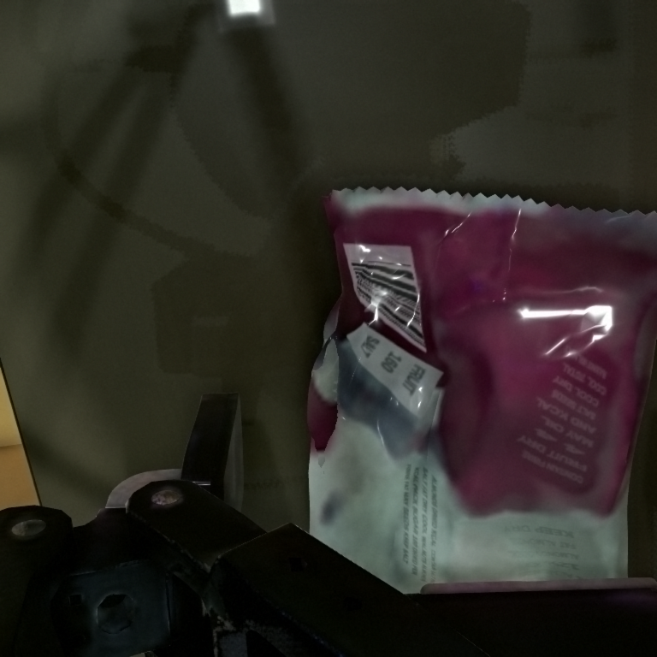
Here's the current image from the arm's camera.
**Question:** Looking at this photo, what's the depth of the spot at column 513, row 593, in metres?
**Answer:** 0.096

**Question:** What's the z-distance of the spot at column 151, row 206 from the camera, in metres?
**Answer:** 0.158

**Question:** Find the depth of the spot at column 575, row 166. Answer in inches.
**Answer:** 6.2

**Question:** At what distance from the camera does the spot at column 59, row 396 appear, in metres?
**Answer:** 0.170

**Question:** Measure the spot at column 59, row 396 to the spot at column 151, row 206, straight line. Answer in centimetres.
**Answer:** 4.7

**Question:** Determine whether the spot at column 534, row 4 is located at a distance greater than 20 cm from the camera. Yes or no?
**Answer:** no

